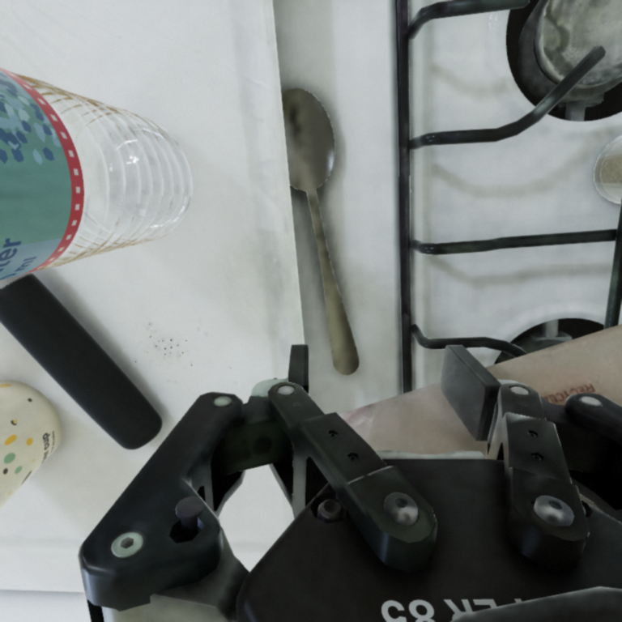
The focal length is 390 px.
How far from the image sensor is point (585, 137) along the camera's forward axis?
0.794 ft

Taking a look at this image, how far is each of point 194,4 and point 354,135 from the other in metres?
0.10

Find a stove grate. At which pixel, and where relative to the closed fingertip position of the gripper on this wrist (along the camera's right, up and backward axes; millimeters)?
[421, 339], offset (41, 4, -71)

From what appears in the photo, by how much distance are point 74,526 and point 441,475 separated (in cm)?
30.9

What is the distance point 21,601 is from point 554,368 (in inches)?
16.75

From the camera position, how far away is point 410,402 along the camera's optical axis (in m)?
0.20

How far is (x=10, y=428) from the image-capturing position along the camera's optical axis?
0.23 metres

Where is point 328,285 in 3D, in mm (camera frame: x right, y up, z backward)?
(11, 16, -253)

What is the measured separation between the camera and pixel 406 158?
0.23 m

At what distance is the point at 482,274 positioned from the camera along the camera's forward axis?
27.4cm

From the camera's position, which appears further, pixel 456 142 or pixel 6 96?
pixel 456 142

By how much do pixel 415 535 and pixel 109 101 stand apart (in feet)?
0.75

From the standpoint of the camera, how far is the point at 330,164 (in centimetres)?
23.1

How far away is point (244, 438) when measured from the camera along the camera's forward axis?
0.11 m

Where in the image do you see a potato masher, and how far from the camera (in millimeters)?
(64, 338), 217 millimeters

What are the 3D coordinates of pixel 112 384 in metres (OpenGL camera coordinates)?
(-0.115, -0.042, -0.229)

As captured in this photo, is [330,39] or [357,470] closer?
[357,470]

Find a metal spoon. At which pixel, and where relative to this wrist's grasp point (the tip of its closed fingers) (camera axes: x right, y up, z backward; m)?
(307,146), offset (-0.029, 0.120, -0.063)

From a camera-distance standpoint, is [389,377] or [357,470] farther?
[389,377]

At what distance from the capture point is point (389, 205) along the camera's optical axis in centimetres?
24.2
